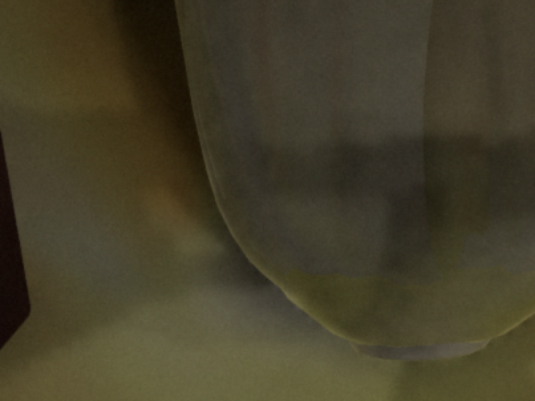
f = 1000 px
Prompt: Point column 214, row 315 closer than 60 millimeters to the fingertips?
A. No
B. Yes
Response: A

